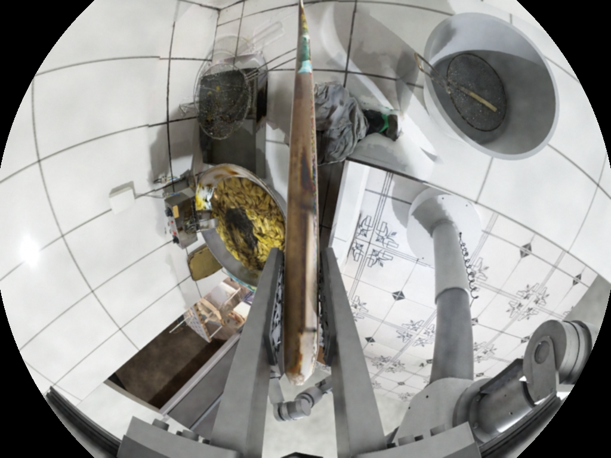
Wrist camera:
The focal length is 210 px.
Taking the long wooden spatula at pixel (301, 237) as the closer one, how much farther is the steel fryer control box at pixel (175, 204)? roughly 735 mm
Taking the spot at pixel (381, 74) as the closer one, how much farther is the large pan at pixel (209, 183)? roughly 343 mm
Taking the spot at pixel (356, 129) as the closer one, how much farther is the spot at pixel (197, 203)? roughly 313 mm
What's the range from the camera to the spot at pixel (538, 187)? roughly 414 mm
